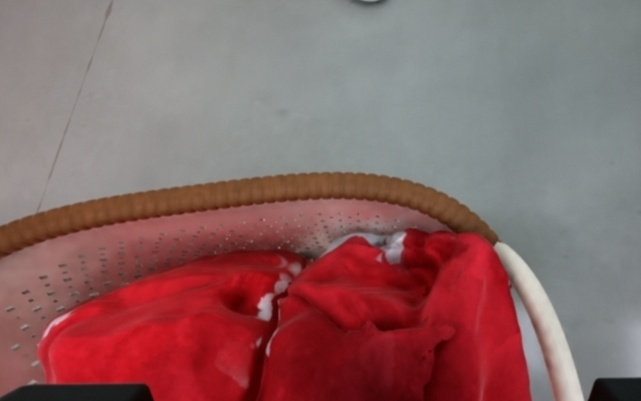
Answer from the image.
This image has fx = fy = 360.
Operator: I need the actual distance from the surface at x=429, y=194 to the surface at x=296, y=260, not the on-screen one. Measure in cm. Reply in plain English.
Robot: Measured point to point, the surface at x=429, y=194 and the surface at x=296, y=260 are 13 centimetres apart.
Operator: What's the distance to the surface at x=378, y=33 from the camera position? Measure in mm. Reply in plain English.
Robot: From the lens, the surface at x=378, y=33 is about 368 millimetres away.
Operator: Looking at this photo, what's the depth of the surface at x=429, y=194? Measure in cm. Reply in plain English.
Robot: The z-distance from the camera to the surface at x=429, y=194 is 17 centimetres.
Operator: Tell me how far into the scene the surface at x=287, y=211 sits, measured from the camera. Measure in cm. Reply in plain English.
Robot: Seen from the camera, the surface at x=287, y=211 lies at a depth of 21 centimetres.
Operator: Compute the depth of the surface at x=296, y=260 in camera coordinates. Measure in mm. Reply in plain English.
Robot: Measured from the camera, the surface at x=296, y=260 is 271 millimetres away.
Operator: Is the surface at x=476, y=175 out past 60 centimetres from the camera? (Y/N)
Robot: N
